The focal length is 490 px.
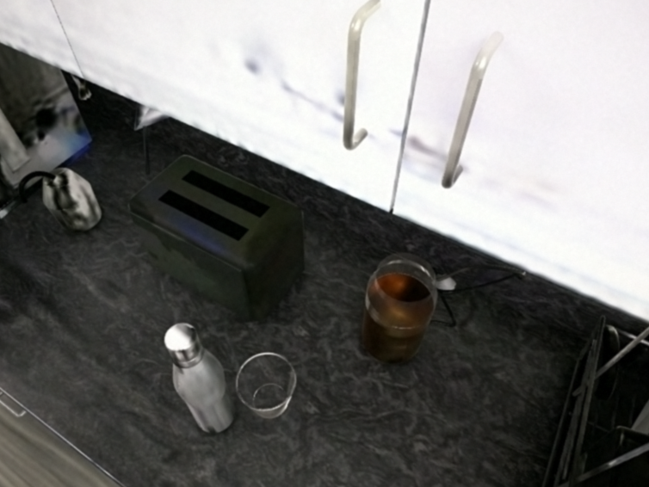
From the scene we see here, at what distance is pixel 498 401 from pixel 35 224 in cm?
96.4

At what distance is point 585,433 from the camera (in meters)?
0.746

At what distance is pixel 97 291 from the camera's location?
919 mm

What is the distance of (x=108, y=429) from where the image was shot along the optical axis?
2.491 feet

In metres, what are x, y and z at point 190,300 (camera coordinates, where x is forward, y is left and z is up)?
(0.908, 0.249, -0.107)

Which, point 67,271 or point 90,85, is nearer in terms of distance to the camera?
point 67,271

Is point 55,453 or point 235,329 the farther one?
point 55,453

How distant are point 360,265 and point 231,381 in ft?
1.080

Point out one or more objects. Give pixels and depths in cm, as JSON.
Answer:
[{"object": "drinking glass", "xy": [267, 381], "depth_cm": 80.4}, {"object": "toaster", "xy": [254, 249], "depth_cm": 75.6}, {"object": "steel bottle", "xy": [196, 385], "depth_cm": 62.1}]

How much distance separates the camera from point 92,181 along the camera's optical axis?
3.620 feet

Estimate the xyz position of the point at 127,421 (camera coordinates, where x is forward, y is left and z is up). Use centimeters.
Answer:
(76.8, 31.0, -28.0)

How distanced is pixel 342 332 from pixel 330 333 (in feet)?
0.066

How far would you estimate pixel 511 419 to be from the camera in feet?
2.547

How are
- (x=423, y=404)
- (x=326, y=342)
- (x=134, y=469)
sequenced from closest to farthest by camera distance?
(x=134, y=469) → (x=423, y=404) → (x=326, y=342)

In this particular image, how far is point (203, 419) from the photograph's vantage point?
0.705 m

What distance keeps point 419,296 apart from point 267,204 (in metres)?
0.291

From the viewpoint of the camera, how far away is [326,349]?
2.785 feet

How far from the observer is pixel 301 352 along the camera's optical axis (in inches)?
33.28
